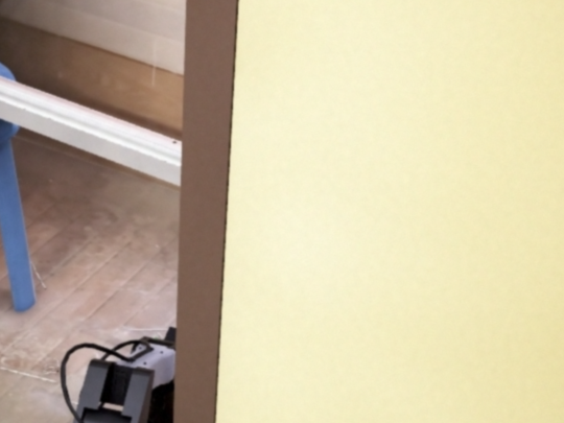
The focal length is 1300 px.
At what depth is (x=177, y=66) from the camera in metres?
2.919

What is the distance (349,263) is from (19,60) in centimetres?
194.2

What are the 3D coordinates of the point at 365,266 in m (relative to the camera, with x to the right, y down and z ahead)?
(0.087, 0.058, 1.359)

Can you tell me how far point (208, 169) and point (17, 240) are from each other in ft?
4.181

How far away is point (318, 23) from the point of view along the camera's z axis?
125.2cm

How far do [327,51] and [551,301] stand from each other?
0.328 m

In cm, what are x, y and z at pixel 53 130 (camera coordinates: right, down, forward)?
(-41.3, -14.7, 236.0)

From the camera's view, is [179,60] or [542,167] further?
[179,60]

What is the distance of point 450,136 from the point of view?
1.240 metres

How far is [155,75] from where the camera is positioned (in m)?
2.960

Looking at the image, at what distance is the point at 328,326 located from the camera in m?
1.420

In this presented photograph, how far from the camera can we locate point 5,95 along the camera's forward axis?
2.413 metres

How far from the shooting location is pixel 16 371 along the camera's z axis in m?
2.486

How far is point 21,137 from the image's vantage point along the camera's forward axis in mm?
3244

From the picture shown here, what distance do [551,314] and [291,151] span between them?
1.014 feet
